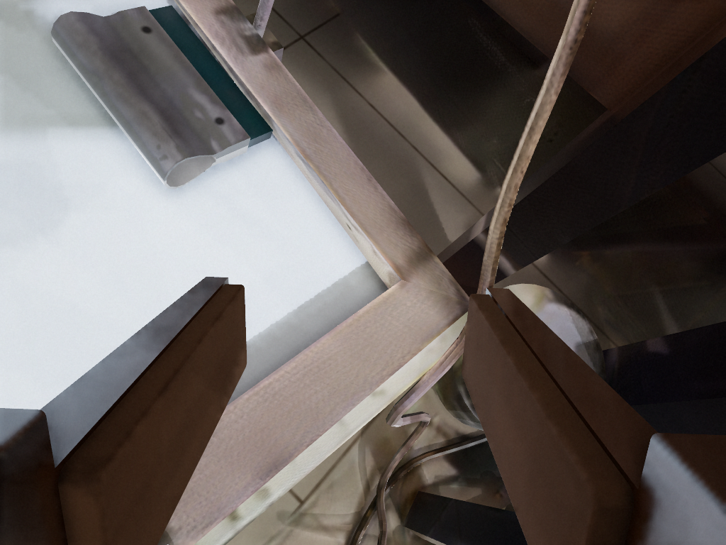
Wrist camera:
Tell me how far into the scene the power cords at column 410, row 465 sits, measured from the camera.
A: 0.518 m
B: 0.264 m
A
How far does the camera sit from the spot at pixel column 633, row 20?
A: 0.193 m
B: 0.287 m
B
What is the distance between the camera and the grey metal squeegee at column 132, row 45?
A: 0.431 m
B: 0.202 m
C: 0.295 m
C
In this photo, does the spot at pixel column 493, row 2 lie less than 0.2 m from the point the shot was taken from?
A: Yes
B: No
B
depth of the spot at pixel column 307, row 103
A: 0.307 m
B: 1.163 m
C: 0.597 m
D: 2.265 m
A
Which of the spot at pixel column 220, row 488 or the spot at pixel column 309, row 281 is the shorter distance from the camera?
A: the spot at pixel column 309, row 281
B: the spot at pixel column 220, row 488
B
